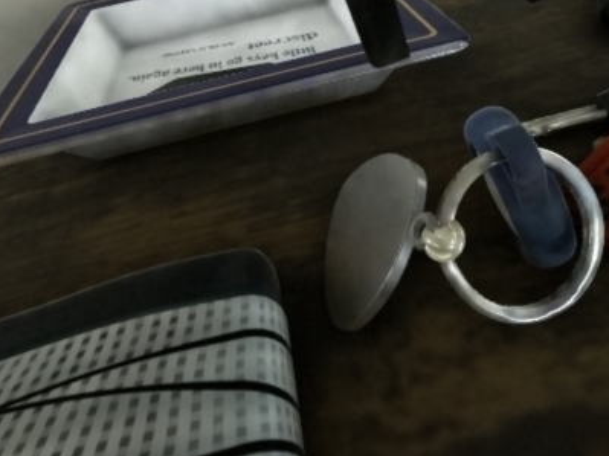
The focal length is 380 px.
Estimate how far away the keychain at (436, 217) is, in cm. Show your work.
Real span ≈ 5.7 cm
Edges: (329, 222), (601, 211)
Span in pixels = sqrt((601 - 329)^2 + (222 - 211)^2) = 272 px
Depth = focal length * real span / span in pixels = 380 * 5.7 / 272 = 8.0 cm
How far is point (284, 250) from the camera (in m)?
0.10
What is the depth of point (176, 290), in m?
0.07
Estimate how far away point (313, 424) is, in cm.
7.5
